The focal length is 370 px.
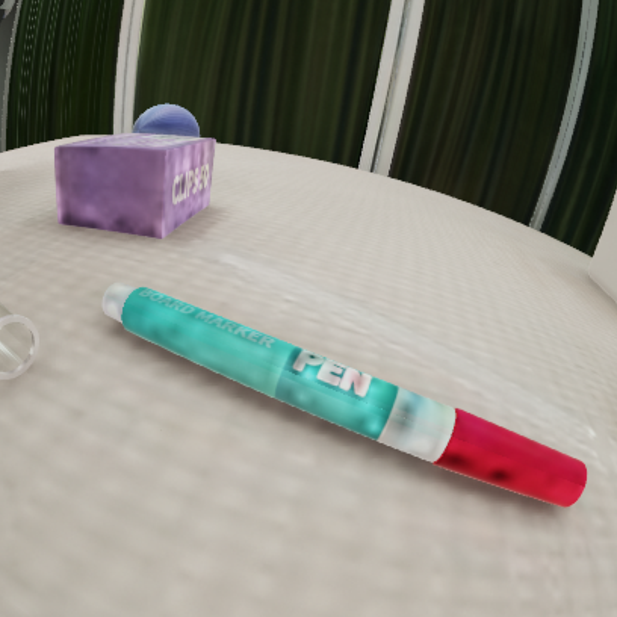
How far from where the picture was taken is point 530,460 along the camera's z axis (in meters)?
0.07

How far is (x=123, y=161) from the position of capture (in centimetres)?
14.7

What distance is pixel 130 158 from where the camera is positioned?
0.480 ft

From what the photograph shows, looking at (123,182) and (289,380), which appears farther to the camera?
(123,182)

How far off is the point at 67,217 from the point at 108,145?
0.05 metres

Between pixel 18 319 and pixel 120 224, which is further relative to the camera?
pixel 120 224

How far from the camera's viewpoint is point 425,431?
0.08m

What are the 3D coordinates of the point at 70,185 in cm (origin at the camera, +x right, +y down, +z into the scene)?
(-12.0, -6.7, 15.4)

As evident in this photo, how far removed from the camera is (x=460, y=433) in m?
0.07

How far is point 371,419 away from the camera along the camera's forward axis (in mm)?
79

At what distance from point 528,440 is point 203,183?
204 millimetres

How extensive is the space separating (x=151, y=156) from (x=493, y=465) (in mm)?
171

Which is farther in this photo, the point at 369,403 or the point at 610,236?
the point at 610,236

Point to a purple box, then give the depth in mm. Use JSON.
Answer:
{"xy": [177, 186], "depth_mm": 168}

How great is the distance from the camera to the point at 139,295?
0.313 ft

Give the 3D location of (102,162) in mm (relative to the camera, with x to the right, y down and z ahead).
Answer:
(-97, -73, 148)

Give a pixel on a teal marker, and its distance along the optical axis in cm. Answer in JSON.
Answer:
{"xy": [266, 369], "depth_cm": 8.5}

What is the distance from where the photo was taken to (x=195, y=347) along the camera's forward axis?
89 millimetres

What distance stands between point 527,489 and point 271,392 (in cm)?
6.9
